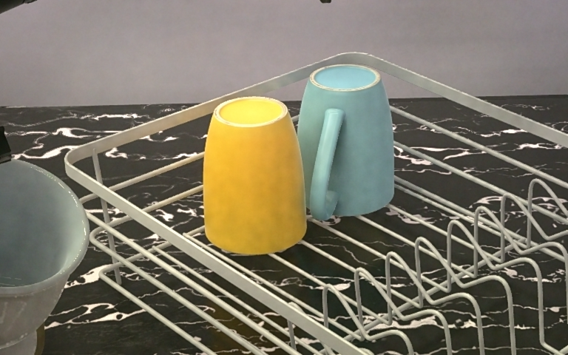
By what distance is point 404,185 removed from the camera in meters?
1.04

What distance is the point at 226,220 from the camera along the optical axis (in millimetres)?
926

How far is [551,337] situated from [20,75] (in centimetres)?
66.7

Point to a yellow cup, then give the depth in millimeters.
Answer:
(236, 192), 912 millimeters

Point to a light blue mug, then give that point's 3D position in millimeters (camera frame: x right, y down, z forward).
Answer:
(336, 183), at (42, 4, 970)

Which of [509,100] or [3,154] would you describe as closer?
[3,154]

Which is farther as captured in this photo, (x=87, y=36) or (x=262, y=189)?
(x=87, y=36)

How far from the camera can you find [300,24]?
1.27 meters

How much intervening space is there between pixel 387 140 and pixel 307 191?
0.08 metres

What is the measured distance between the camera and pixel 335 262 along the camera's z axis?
3.183 ft

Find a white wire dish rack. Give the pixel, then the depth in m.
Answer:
(304, 323), 0.700 m

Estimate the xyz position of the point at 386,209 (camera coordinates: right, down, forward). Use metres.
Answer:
(0.088, 0.028, 1.044)

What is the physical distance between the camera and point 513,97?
1244 mm

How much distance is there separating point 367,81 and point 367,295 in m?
0.17

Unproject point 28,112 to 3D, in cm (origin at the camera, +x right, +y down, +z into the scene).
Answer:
(-25.8, -6.6, 122.5)

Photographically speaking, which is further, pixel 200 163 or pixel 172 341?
pixel 200 163

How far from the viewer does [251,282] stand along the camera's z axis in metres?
0.73

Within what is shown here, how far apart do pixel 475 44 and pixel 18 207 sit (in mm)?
757

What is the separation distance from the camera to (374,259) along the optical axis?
0.97 metres

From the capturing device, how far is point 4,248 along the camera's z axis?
2.130 ft
